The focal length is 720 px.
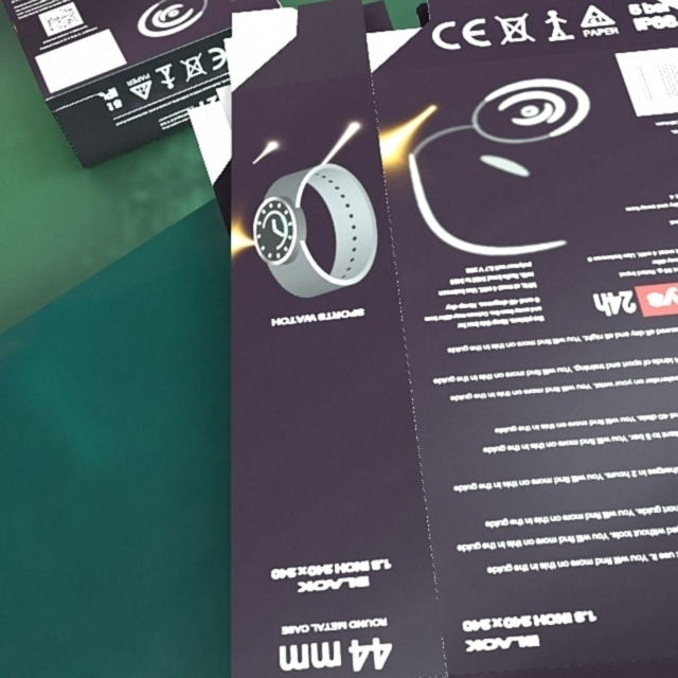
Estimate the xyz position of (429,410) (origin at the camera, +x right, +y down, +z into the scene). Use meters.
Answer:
(0.019, 0.015, 0.150)

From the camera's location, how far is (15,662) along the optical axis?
176 mm

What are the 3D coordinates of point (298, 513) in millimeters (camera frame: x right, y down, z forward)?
(-8, 35, 143)

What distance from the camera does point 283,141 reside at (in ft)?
0.619

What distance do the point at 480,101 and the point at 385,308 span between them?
0.068 m

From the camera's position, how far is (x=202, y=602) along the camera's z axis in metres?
0.180

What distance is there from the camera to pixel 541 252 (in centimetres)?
16.6

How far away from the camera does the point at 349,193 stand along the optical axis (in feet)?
0.586

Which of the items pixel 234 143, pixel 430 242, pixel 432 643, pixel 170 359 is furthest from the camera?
pixel 170 359

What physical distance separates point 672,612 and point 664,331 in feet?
0.191

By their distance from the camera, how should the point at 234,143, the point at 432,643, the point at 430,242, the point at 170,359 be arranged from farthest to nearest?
the point at 170,359
the point at 234,143
the point at 430,242
the point at 432,643

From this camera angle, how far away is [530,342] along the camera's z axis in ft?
0.512

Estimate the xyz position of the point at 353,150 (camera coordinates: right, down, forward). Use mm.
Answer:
(4, -48, 185)

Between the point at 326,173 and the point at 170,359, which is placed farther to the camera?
the point at 170,359

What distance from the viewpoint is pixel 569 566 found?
0.134m

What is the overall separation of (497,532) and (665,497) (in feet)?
0.110

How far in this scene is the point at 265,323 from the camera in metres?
0.164

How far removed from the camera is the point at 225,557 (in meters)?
0.185

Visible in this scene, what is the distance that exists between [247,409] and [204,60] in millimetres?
194

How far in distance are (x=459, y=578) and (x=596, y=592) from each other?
0.025 m

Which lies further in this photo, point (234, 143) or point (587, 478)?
point (234, 143)

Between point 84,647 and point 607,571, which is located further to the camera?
point 84,647

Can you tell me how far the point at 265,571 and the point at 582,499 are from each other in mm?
63
